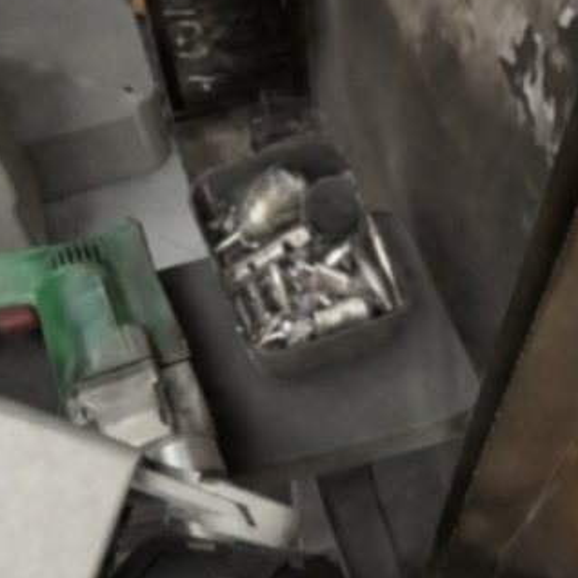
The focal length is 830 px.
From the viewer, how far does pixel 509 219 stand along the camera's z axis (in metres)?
0.624

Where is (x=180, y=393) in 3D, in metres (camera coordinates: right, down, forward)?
(-0.066, 0.064, 0.500)

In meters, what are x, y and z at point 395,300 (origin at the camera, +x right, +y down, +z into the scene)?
(0.069, 0.008, 0.549)

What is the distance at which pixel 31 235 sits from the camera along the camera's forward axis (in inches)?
32.25

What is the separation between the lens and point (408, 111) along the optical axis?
32.39 inches

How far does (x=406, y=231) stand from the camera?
621 mm

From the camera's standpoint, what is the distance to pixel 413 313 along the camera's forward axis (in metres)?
0.582

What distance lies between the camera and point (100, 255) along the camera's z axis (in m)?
0.562

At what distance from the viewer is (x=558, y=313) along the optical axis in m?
0.387

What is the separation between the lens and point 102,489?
236 millimetres
